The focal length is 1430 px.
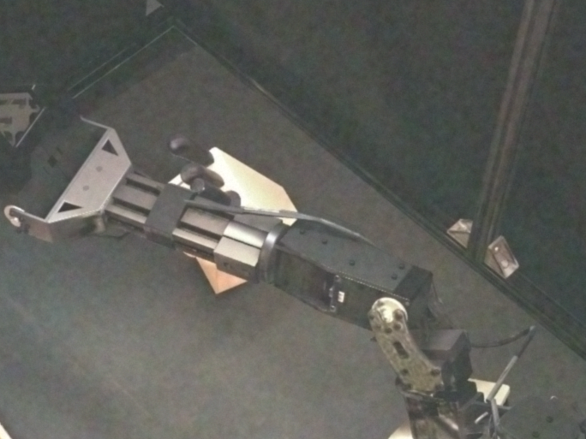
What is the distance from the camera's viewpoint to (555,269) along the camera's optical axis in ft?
4.383

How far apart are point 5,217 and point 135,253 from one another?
137mm

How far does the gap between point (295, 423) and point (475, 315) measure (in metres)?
0.206

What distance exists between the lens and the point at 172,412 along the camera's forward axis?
130.1cm

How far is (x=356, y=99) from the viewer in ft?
4.639

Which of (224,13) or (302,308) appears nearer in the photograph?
(302,308)

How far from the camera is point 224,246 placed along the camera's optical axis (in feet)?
3.437

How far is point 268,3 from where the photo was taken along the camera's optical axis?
142.7 centimetres

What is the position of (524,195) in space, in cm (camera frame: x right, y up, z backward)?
(20.8, 2.2, -129.8)

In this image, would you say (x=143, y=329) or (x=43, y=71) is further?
(x=43, y=71)

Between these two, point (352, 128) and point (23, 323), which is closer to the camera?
point (23, 323)

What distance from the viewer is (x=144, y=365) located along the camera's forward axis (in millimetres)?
1326

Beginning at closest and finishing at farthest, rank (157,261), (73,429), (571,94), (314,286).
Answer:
(314,286) → (571,94) → (73,429) → (157,261)

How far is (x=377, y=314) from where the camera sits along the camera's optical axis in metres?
1.005

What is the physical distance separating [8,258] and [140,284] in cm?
13.4

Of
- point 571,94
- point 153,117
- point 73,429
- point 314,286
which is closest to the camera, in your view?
point 314,286

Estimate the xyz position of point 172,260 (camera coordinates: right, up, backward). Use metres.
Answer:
(-0.117, -0.040, -1.390)

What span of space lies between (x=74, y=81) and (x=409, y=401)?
60.5 cm

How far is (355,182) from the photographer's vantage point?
1447 mm

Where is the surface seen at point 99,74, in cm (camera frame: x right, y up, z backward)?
(-20.4, 15.3, -150.7)

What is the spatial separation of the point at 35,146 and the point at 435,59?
384 mm

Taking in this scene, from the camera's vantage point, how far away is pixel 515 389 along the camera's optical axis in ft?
4.345

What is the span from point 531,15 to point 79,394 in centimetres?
53.4
